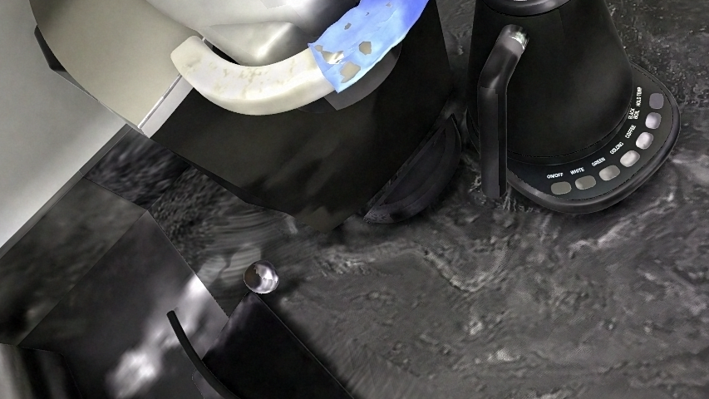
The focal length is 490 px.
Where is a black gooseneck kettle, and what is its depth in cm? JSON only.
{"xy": [521, 111], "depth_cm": 39.0}
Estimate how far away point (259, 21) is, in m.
0.239
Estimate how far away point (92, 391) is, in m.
0.514
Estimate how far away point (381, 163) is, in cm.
48.9
